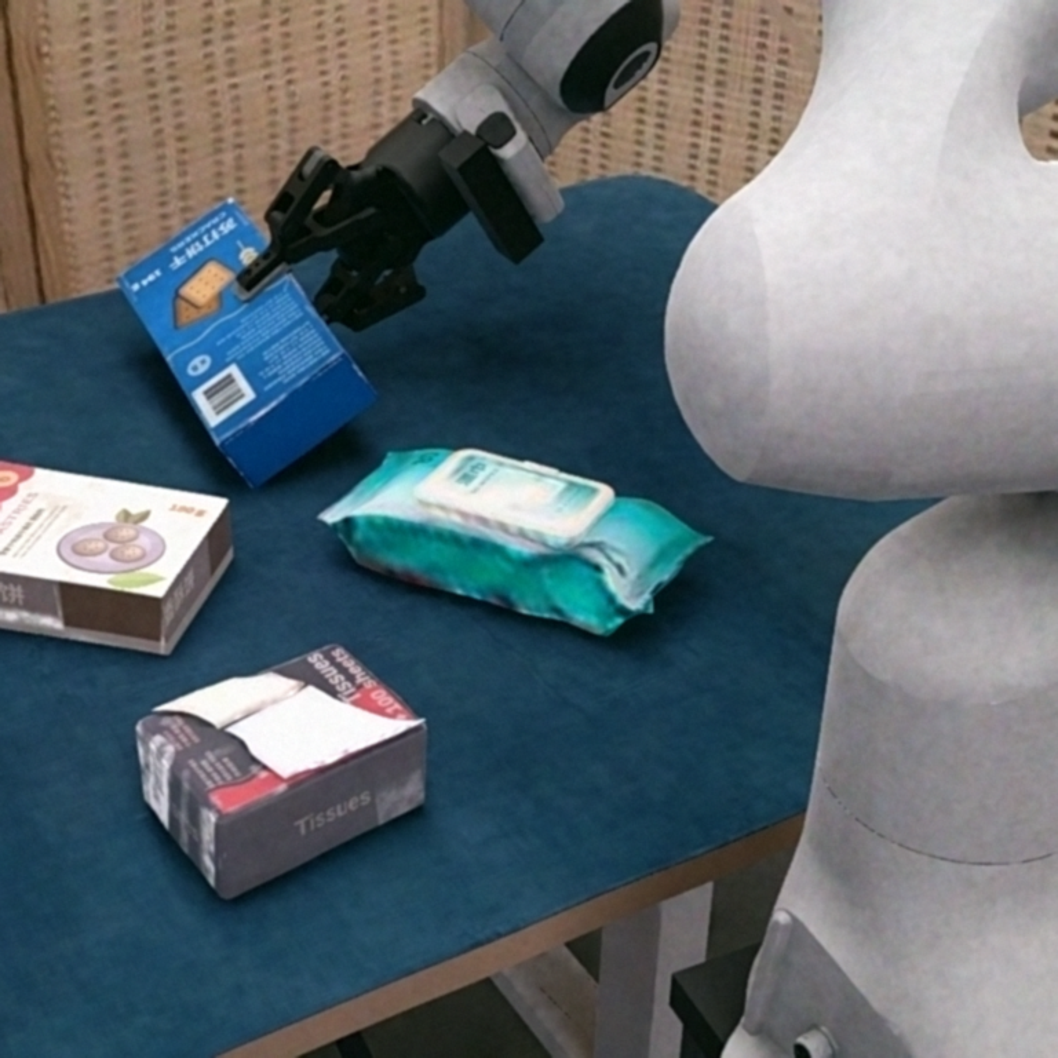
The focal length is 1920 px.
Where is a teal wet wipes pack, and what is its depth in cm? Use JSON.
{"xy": [595, 576], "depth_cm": 105.8}
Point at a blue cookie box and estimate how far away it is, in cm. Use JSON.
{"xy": [284, 387], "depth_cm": 116.7}
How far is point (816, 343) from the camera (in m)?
0.586
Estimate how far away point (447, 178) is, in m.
1.238
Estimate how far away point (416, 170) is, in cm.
123.3
